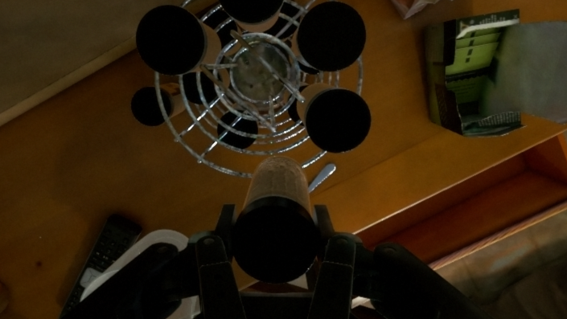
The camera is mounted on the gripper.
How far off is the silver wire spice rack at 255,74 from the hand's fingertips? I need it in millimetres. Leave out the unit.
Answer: 279
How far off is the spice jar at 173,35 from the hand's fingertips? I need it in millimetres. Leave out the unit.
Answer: 132
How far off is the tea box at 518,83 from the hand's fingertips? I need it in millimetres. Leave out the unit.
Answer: 349
